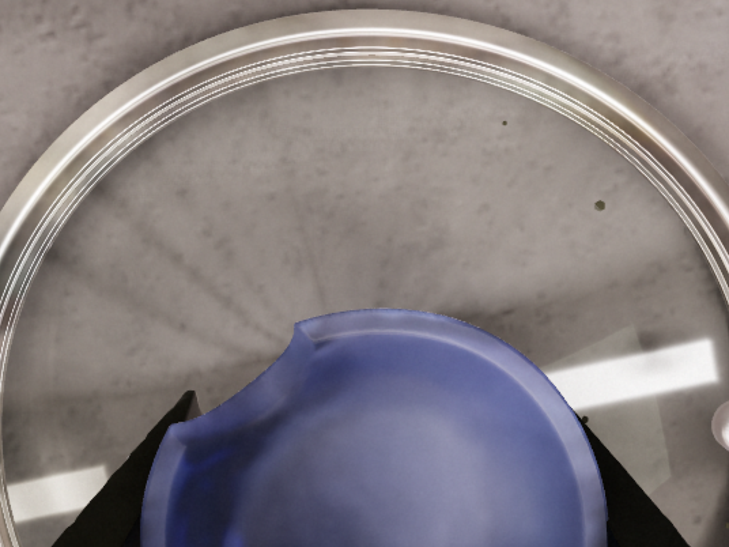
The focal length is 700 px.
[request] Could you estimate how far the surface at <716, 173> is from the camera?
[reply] 13.5 cm
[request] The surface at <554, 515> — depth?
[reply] 9.4 cm
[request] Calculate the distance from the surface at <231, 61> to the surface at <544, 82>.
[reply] 6.1 cm
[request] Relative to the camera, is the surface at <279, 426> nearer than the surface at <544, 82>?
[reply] yes
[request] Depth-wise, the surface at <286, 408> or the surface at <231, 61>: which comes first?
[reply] the surface at <286, 408>
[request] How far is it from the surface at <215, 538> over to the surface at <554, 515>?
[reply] 4.7 cm
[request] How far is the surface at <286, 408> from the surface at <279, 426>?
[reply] 0.3 cm
